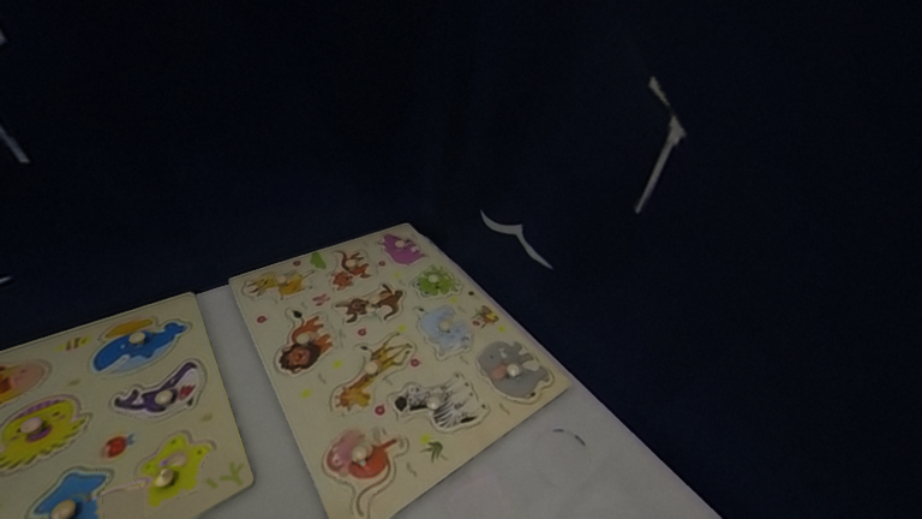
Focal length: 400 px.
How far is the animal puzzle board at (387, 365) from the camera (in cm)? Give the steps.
Real span ≈ 22.2 cm
Edge pixels: (283, 410), (504, 316)
Span in the image = √((504 - 283)² + (410 - 316)²) = 240 px
Distance from the camera = focal length · real span / span in the image = 400 · 22.2 / 240 = 37.0 cm
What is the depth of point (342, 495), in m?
0.281
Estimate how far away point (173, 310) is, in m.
0.391
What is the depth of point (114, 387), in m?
0.326
